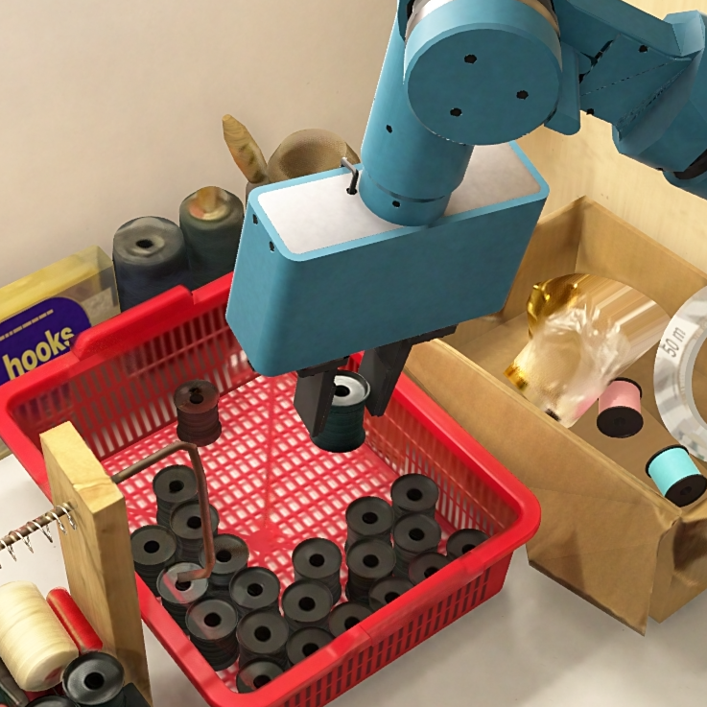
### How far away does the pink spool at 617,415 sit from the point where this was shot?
97.6 cm.

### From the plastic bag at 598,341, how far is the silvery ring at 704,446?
9.8 cm.

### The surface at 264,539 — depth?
97.7 cm.

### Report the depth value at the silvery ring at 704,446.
99.0 cm.

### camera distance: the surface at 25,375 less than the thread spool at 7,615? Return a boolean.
False

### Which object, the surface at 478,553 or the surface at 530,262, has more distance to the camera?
The surface at 530,262.

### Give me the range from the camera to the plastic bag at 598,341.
97.1 cm.

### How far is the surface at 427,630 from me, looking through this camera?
91.6 cm.

